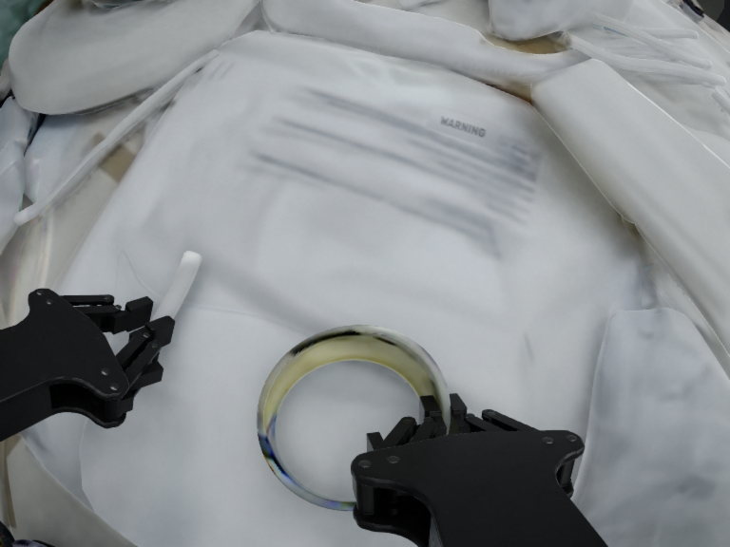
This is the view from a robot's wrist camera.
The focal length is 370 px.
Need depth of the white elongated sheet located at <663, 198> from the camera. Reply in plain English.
21.1 centimetres, roughly.
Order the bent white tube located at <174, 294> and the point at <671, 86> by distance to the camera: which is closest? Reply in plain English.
Should be the bent white tube located at <174, 294>.
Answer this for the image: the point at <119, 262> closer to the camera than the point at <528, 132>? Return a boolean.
true
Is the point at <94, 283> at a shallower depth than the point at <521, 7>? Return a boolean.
true
